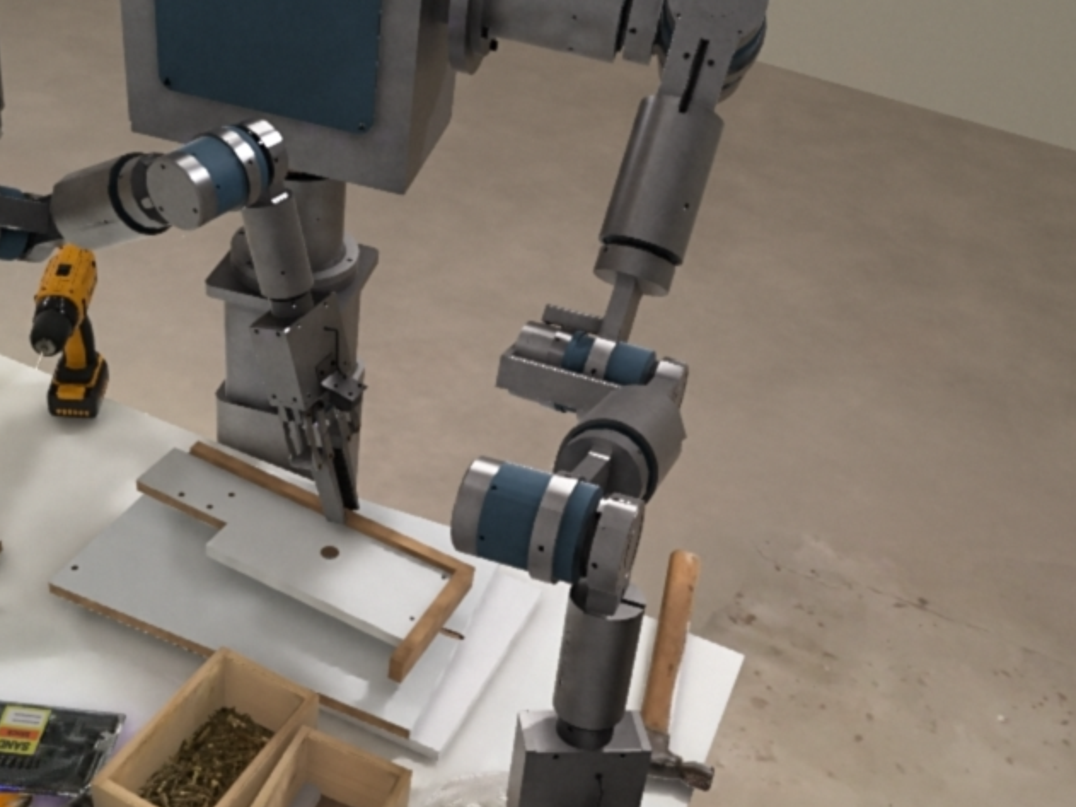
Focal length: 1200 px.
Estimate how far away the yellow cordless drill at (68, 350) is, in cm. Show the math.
Actual size ≈ 18.7 cm
Endpoints: (56, 250), (76, 417)
Size in pixels = sqrt((76 - 56)^2 + (417 - 250)^2) = 168 px
Depth = focal length * actual size / size in pixels = 1200 * 18.7 / 168 = 133.6 cm
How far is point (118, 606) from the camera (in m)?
1.13
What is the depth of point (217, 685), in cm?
105.4
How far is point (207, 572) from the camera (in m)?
1.18
